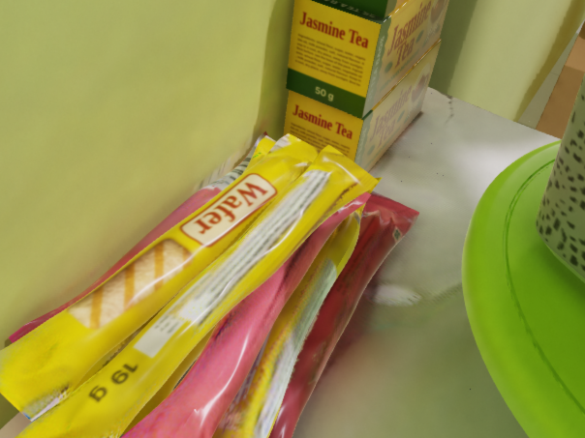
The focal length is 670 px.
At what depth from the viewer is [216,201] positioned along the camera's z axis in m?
0.329

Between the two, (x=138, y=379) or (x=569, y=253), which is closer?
(x=138, y=379)

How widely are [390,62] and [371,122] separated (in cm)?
3.8

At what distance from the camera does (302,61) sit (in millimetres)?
407

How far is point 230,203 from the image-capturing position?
327 mm

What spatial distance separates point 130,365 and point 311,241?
0.392 ft

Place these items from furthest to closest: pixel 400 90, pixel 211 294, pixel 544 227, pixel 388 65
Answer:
pixel 400 90, pixel 388 65, pixel 544 227, pixel 211 294

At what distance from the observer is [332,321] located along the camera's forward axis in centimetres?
33.7

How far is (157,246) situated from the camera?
305 millimetres

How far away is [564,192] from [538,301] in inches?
1.93

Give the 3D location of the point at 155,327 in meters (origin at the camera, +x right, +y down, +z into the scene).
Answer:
(-0.056, 0.045, 0.273)

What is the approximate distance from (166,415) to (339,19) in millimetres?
233

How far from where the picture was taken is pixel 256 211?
331mm

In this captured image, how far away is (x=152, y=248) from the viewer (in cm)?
30.4

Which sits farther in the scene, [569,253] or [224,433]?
[569,253]

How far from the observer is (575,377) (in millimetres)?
266

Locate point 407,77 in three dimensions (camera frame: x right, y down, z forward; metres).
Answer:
(0.077, -0.095, 0.464)

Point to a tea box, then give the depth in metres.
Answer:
[329, 70], 0.401 metres
